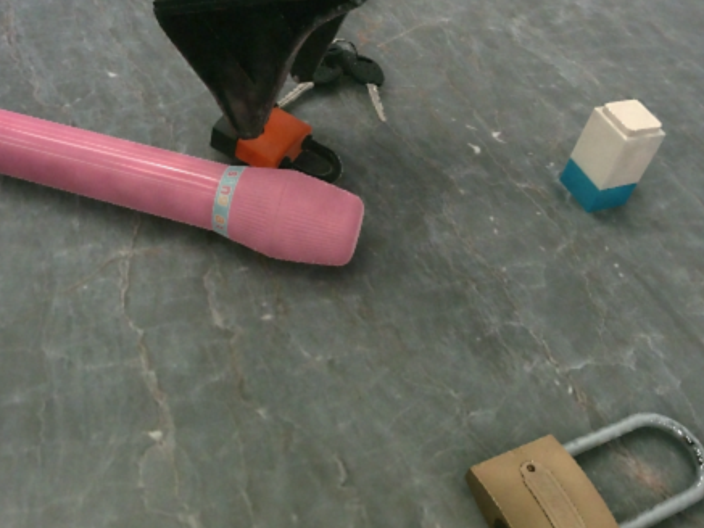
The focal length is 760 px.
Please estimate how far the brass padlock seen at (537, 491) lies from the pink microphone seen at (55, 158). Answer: Close to 27.3cm.
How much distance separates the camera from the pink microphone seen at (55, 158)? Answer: Depth: 37.7cm.
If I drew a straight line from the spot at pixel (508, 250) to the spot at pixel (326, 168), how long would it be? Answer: They're about 11.8cm apart.
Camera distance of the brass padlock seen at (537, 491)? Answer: The camera is 31.0cm from the brass padlock seen at (537, 491).
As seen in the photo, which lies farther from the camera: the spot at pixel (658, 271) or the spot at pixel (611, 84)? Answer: That's the spot at pixel (611, 84).
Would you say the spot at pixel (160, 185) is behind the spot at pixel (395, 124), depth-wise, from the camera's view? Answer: No
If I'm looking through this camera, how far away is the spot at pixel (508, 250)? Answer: 43.1cm from the camera.
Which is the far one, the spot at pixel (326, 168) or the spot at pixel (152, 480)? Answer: I think the spot at pixel (326, 168).
